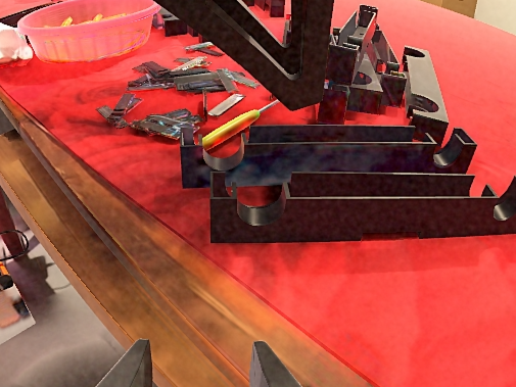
From the end effector fingertips to the pink basin at (69, 48) it is 37.6 centimeters.
The hand-frame displacement from the fingertips to the dark grey strip at (149, 125) is 4.0 centimeters left, 1.3 centimeters up and 20.5 centimeters forward.
The black plastic housing at (425, 211) sits 14.5 centimeters from the gripper's fingertips.
Seen from the wrist camera, the piled housing at (347, 64) is offset from the fingertips by 10.5 centimeters right.
To line the gripper up with the surface at (468, 344), it needs to move 11.8 centimeters right.
Along where the gripper points, the separation between its tips and the piled housing at (347, 64) is 21.5 centimeters.
